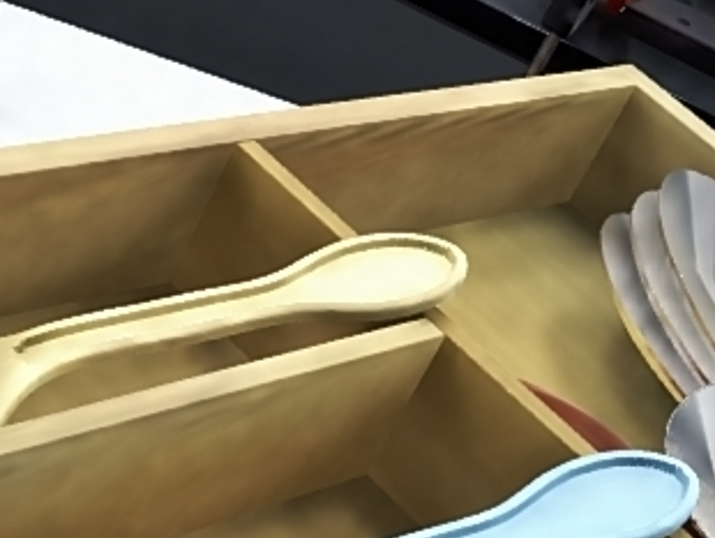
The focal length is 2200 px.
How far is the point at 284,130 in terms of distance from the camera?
17.58 inches

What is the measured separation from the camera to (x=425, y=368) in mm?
411

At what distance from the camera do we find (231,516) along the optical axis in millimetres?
395

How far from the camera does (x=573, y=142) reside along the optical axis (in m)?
0.540

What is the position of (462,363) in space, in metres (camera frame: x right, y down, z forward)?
(0.019, 0.017, 0.407)

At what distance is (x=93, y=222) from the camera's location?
16.43 inches

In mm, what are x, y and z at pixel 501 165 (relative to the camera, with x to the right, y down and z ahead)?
(34, -24, 522)

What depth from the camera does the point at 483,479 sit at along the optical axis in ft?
1.336

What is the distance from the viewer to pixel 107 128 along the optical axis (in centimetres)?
73.9

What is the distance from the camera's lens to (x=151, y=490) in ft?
1.201

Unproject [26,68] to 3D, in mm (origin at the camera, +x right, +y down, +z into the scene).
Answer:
(-114, -69, 753)

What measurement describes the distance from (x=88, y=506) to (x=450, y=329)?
0.286 ft

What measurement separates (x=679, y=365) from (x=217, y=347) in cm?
11.9

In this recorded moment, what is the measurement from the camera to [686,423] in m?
0.446
